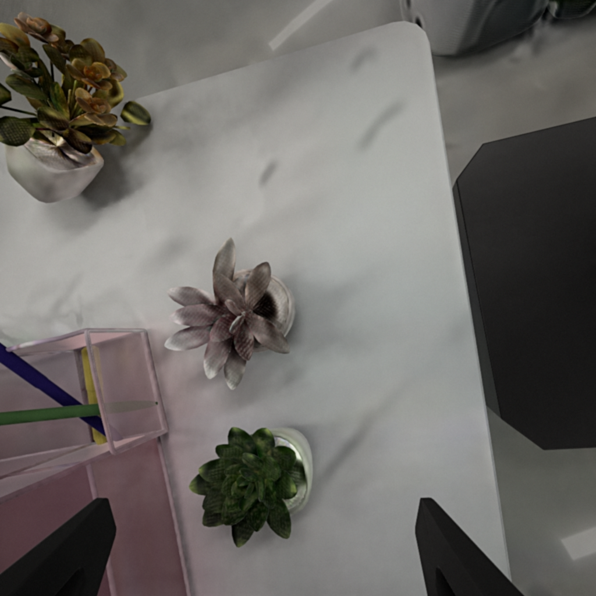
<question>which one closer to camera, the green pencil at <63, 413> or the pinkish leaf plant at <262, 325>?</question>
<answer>the pinkish leaf plant</answer>
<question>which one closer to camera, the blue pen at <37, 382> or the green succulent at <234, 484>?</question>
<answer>the green succulent</answer>
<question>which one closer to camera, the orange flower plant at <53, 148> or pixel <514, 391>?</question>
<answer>the orange flower plant at <53, 148></answer>
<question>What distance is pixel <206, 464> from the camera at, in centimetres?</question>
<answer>23.4cm</answer>
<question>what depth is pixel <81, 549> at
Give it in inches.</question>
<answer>3.4in</answer>
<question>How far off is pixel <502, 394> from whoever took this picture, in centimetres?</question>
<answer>70.1cm</answer>
